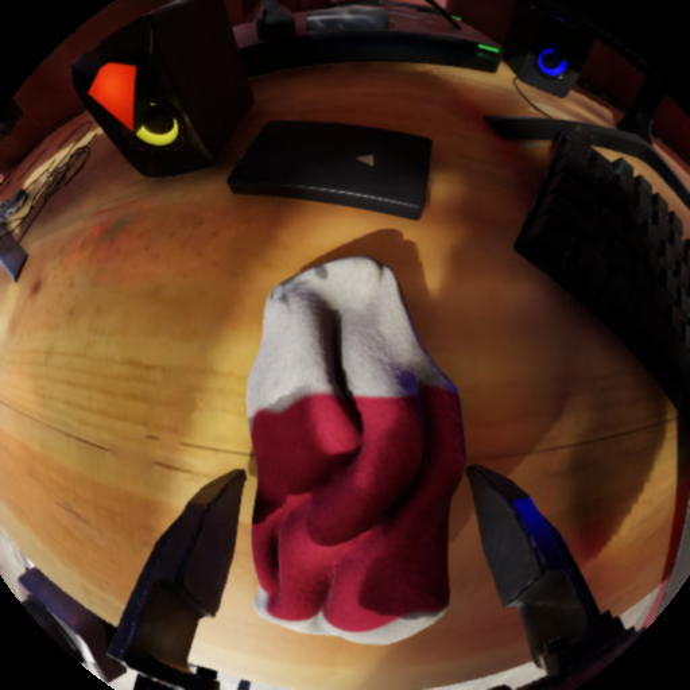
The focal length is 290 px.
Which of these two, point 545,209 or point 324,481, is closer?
point 324,481

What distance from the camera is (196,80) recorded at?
0.269 ft

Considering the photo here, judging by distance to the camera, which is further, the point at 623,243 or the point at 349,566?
the point at 623,243

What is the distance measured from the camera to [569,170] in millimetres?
103

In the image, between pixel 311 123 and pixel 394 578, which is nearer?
pixel 394 578

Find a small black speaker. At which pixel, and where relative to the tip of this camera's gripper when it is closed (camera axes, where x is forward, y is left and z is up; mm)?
(185, 89), offset (-14, 78, 164)

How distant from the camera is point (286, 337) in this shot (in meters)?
0.086

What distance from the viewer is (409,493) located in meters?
0.076

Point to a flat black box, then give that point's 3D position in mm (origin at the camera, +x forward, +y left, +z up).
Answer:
(297,154), at (117, 23, 93)

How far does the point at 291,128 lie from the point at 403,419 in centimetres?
15.3

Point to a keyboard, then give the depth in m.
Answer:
(594, 241), 0.095 m

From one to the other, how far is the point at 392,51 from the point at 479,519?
31.6 cm

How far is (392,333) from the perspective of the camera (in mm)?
86

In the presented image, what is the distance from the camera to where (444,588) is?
6.4cm

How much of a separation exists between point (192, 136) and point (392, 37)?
0.186 metres

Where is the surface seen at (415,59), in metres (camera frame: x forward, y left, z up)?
(0.156, -0.062, 0.251)

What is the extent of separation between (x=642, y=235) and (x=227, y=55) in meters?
0.263

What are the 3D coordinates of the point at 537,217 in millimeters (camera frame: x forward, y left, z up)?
(109, -94, 63)

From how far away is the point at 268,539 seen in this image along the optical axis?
0.079 m

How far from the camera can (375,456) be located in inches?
2.78
